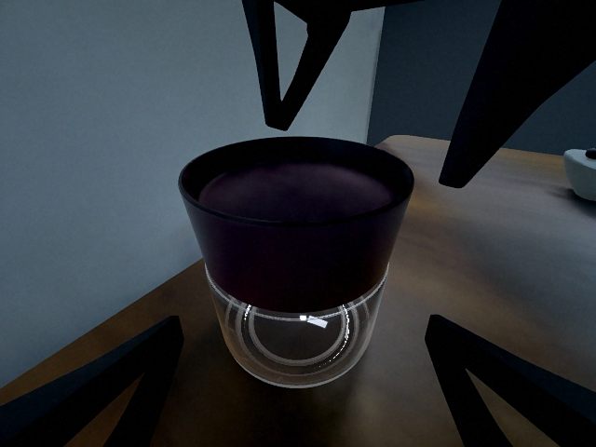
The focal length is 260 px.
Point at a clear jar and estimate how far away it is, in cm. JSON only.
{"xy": [280, 347], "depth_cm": 10.3}
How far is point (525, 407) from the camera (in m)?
0.061
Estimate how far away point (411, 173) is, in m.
0.099
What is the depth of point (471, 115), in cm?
6.6
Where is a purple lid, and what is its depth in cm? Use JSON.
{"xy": [272, 241], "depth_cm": 7.3}
